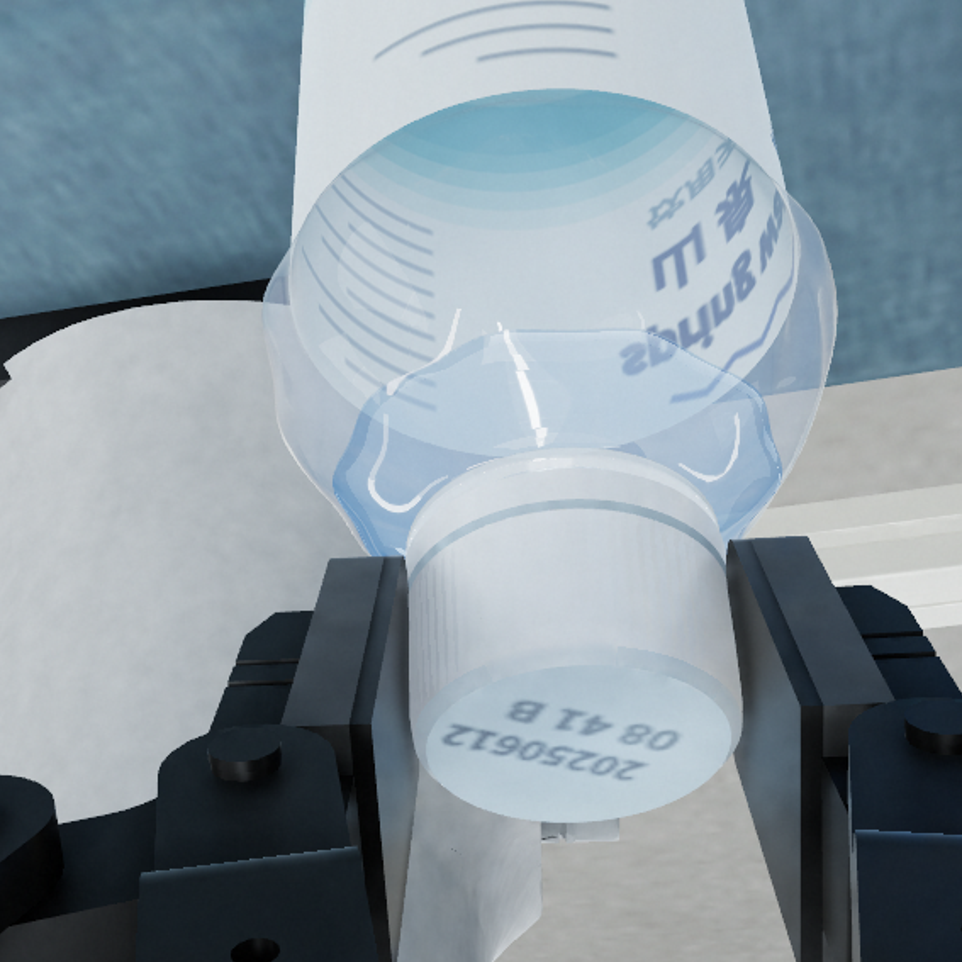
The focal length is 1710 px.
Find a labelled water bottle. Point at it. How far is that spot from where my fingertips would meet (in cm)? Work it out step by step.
Where the fingertips would meet: at (573, 673), depth ≈ 15.3 cm
Labelled water bottle: at (682, 301), depth ≈ 15.5 cm
Forward = object depth − fingertip depth = 15.5 − 15.3 = 0.2 cm
Right of the fingertips ≈ 1.0 cm
Down from the fingertips ≈ -3.4 cm
Straight-line distance = √(forward² + right² + down²) = √(0.2² + 1.0² + (-3.4)²) = 3.5 cm
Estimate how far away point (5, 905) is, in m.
0.11
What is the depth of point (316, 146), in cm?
18.3
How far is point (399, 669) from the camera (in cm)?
14.6
